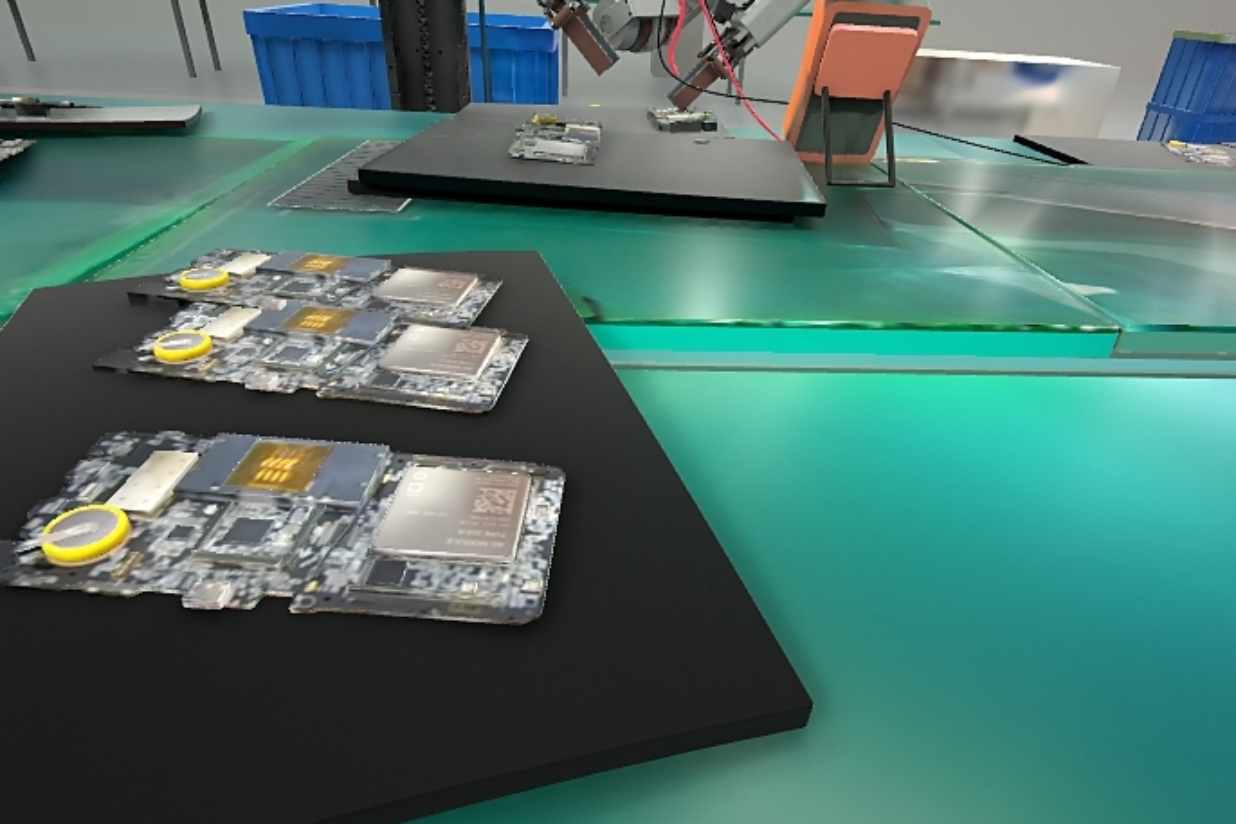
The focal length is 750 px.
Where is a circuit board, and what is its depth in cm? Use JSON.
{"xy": [460, 512], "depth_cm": 23.5}
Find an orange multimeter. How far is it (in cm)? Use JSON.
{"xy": [867, 82], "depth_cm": 70.3}
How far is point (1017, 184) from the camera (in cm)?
75.3
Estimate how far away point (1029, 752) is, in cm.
20.8
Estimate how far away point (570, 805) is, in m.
0.188
